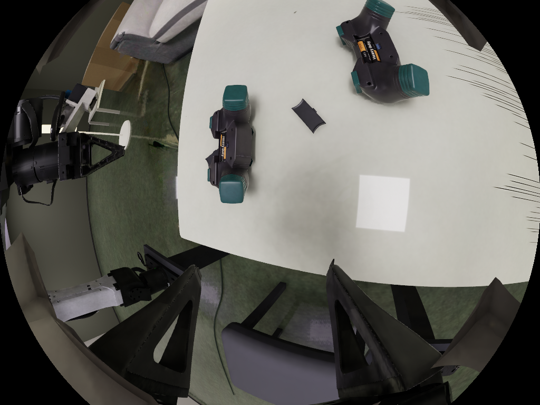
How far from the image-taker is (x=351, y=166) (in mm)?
214

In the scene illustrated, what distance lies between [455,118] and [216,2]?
595 millimetres

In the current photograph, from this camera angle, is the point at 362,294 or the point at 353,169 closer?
the point at 362,294

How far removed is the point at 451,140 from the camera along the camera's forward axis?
146mm

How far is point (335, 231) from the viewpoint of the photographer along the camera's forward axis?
232mm

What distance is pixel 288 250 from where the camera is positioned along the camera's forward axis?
266 millimetres

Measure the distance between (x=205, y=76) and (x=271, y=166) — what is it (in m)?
0.250

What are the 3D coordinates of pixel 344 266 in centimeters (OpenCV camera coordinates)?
(10.2, 8.7, 23.0)

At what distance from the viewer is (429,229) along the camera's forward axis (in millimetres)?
173

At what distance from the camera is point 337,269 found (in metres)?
0.089

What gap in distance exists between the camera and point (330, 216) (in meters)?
0.233

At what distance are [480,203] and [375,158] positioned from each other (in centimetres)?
17.2

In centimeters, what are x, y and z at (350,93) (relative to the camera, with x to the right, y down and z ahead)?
(10.6, -14.3, 20.1)

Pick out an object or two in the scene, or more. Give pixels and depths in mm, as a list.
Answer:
- u-shaped gadget (237,128): 234 mm
- stool (281,379): 359 mm
- dark grey battery cover (311,114): 226 mm

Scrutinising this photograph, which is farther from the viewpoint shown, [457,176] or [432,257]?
[432,257]

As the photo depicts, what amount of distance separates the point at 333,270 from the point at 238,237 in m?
0.232

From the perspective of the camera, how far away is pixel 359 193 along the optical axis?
0.214 m
